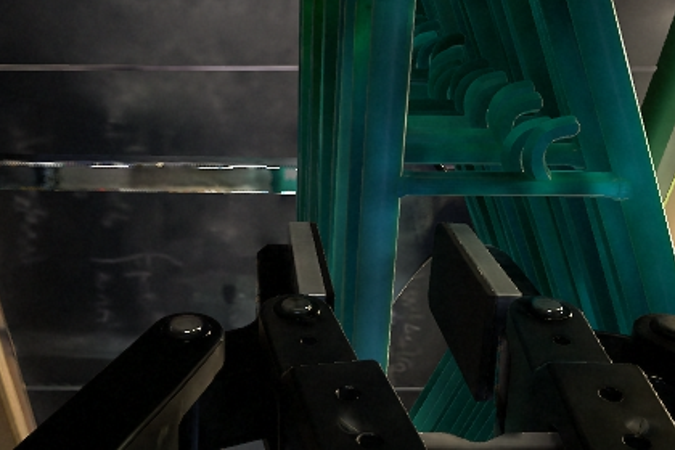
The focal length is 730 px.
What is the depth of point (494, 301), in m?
0.13
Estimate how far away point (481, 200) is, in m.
0.35
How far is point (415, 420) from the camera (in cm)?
45.9
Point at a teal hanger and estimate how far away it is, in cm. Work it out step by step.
Position in the image: (391, 89)
Opposite edges: (365, 140), (634, 90)
Apparent size = √((634 − 365)² + (140 − 90)²) = 274 px
True size ≈ 5.6 cm
Distance from the camera = focal length × true size / apparent size = 730 × 5.6 / 274 = 14.9 cm
